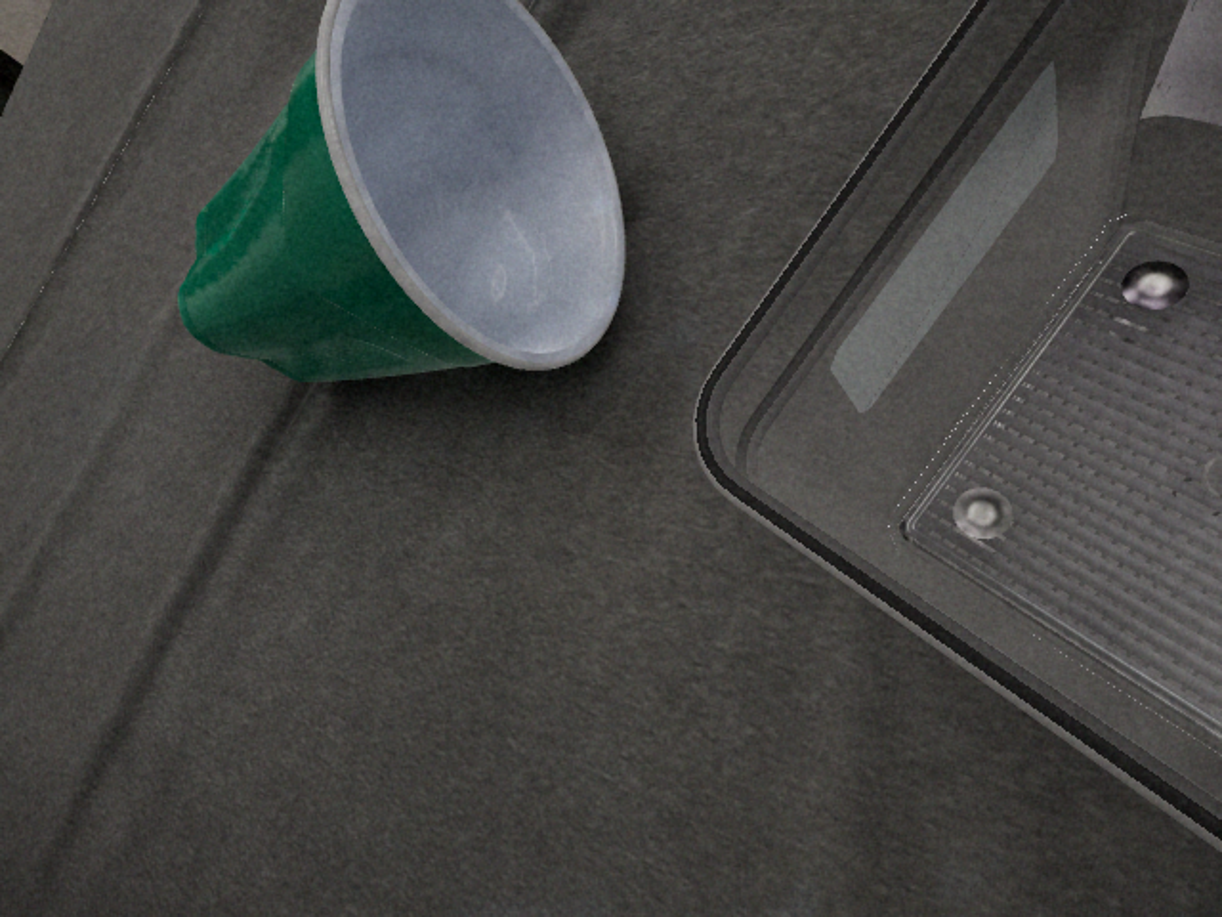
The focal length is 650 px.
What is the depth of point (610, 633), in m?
0.17
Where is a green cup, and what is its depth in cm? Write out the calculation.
Position in the image: (413, 148)
Edge pixels: (217, 191), (618, 191)
Span in pixels = 618 - 217 = 401 px
Actual span ≈ 11.9 cm
Depth = focal length * actual span / span in pixels = 650 * 11.9 / 401 = 19.3 cm
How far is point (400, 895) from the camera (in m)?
0.18
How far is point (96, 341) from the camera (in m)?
0.34
